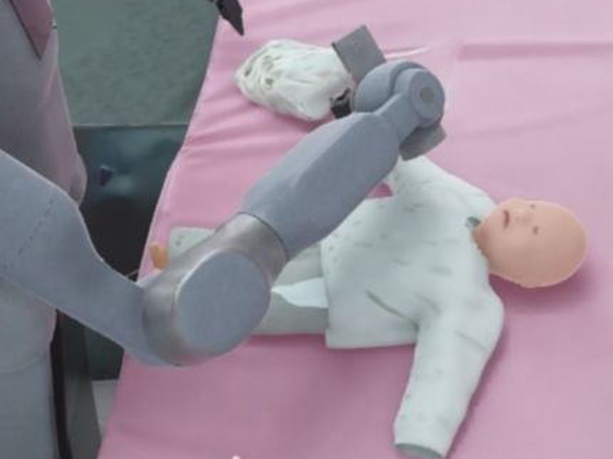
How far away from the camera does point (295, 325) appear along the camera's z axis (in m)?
1.287

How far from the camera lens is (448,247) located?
4.150ft

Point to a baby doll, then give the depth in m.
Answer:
[519,228], 1.258 m

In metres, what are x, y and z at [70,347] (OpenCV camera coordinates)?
(-0.279, 0.141, 1.401)

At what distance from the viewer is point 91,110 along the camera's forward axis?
2.842 metres

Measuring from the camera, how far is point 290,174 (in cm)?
109.3

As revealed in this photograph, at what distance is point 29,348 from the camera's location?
48.29 inches

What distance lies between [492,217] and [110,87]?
179.8cm

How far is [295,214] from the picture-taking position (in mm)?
1080

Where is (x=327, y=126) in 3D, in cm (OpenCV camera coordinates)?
(2.2, -10.7, 117.0)

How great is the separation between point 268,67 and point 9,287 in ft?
1.842

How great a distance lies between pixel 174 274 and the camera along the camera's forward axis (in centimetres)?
99.8

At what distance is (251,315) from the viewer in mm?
1012
